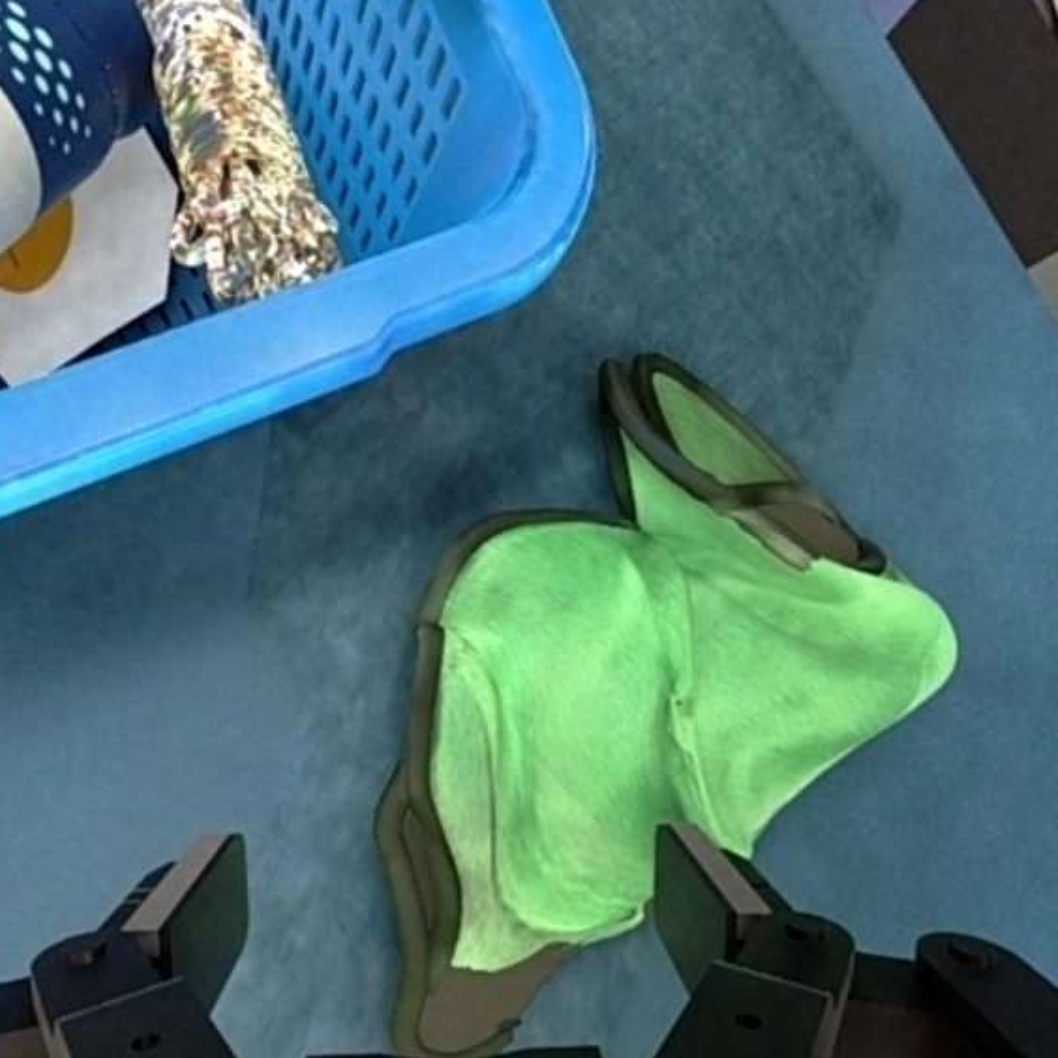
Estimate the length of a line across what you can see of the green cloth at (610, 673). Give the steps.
True size ≈ 20.5 cm
Edge pixels: (388, 884), (811, 485)
Size in pixels = √((811 - 388)² + (884 - 485)²) = 581 px
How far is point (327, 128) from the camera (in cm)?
23.8
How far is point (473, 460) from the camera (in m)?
0.271
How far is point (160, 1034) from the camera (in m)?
0.073
